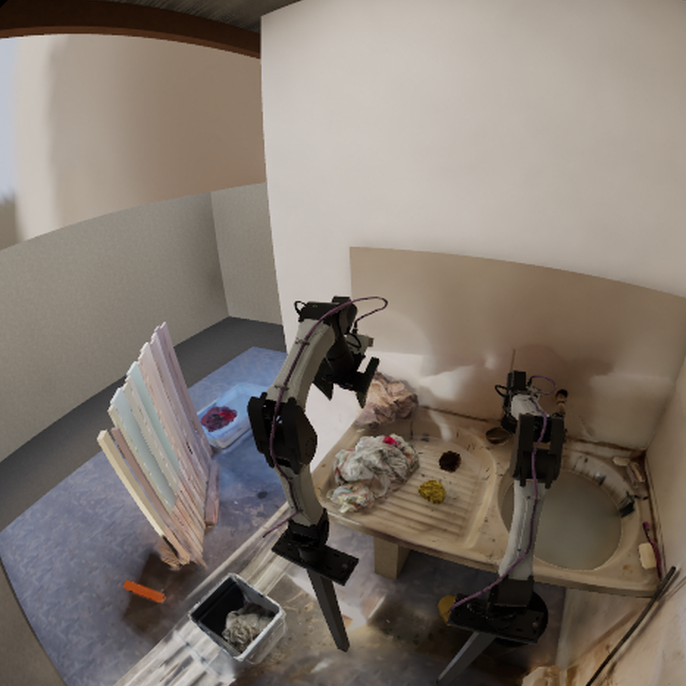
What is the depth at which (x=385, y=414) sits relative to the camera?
1183 mm

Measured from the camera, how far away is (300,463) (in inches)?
22.28

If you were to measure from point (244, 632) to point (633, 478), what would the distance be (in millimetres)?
1610

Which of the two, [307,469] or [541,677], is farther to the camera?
[541,677]

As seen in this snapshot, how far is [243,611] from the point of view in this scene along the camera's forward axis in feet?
4.145

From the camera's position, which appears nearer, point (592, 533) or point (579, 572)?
point (579, 572)

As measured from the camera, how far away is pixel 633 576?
520 mm

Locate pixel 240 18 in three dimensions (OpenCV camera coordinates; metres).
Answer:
(-0.406, -1.202, 0.881)

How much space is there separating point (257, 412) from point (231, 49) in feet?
4.342

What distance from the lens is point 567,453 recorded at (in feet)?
3.204

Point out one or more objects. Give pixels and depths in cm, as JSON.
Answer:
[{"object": "round sink basin", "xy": [630, 500], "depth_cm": 74.5}, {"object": "rectangular bin", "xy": [228, 592], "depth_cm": 124.0}, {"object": "beige towel", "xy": [379, 407], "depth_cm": 119.3}]

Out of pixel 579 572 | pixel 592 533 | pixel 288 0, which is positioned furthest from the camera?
pixel 288 0

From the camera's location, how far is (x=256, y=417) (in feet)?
1.809

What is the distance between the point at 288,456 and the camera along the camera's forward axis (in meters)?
0.563

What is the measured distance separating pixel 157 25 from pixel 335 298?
106.2 cm

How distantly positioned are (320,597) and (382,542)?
572 millimetres

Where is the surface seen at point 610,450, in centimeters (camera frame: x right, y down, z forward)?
(89.3, 35.1, 90.2)

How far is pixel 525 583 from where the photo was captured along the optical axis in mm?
481
